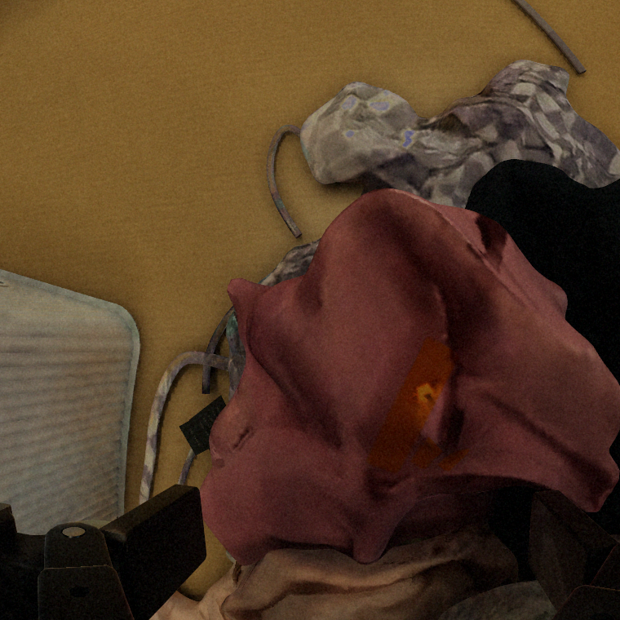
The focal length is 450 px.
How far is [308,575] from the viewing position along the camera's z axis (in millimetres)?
165

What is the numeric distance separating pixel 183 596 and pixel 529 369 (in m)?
0.266

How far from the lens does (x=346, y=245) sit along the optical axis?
13.6cm

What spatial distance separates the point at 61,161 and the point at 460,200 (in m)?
0.285

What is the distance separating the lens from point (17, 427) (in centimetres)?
17.5

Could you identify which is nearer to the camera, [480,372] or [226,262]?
[480,372]

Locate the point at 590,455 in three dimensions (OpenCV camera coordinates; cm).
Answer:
(8.5, 4.7, 11.4)

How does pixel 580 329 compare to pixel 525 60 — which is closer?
pixel 580 329

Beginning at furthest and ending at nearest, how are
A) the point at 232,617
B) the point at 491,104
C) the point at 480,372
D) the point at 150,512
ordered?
the point at 491,104
the point at 232,617
the point at 480,372
the point at 150,512

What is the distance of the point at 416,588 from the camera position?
15.1 cm

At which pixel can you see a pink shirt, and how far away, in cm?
(382,378), 13.9 cm

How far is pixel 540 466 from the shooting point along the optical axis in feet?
0.400

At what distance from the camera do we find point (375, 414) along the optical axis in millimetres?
143

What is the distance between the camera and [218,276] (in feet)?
0.856

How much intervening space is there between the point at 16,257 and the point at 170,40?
0.198m

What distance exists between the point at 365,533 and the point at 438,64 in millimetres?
264

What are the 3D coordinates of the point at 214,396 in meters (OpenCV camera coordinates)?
(-0.058, 0.050, 0.258)

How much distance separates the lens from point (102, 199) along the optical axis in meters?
0.281
